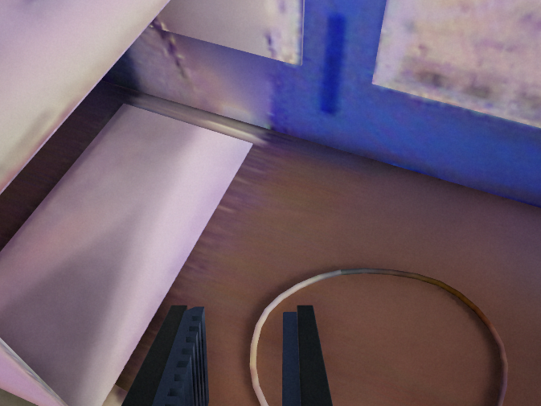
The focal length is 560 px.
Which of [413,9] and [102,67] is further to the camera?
[413,9]

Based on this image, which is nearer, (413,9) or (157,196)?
(413,9)

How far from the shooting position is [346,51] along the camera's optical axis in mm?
156

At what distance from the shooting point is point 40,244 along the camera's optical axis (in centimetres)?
16.9

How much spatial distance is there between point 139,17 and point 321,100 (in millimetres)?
82

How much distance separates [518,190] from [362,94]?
0.06m

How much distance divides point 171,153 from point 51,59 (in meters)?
0.09

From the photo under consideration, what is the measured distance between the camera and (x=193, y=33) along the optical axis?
17.2cm

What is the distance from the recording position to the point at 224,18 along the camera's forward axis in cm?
16.2

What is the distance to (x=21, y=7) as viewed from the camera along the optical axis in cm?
10.1

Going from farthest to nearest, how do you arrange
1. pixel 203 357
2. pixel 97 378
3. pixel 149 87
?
pixel 149 87 → pixel 97 378 → pixel 203 357

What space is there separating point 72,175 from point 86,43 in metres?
0.09

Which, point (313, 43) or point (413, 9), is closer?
point (413, 9)

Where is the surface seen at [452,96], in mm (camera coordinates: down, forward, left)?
(-29, 153, -50)

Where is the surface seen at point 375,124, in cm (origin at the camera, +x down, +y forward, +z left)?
(-2.5, 17.4, -3.3)

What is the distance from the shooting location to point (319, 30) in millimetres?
154

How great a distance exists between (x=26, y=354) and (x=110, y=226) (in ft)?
0.14

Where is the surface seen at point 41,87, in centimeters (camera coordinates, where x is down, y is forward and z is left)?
(-1.9, 9.2, 3.7)

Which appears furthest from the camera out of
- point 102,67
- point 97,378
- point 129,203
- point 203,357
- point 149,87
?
point 149,87

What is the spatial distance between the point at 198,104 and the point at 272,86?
0.03m

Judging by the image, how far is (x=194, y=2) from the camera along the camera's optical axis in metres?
0.16

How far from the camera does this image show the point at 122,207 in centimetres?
17.6

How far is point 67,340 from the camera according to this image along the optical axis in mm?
151
